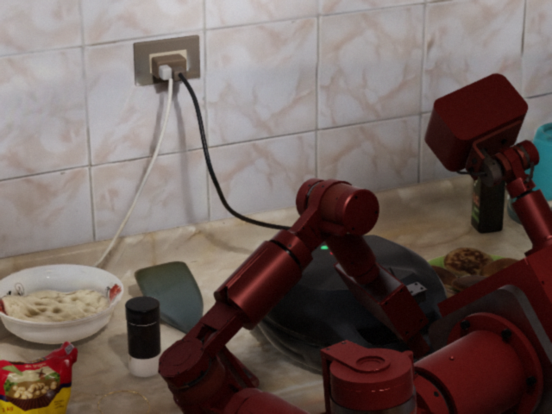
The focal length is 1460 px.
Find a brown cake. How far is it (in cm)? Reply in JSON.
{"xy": [457, 259], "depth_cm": 243.4}
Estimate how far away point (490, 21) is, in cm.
258.2
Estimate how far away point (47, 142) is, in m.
2.322
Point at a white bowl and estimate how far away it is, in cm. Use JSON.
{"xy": [94, 279], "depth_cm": 230.1}
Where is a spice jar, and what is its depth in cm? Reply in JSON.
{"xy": [142, 354], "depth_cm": 210.8}
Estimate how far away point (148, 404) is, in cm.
205.0
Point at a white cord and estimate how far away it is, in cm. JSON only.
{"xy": [163, 72], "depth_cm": 229.1}
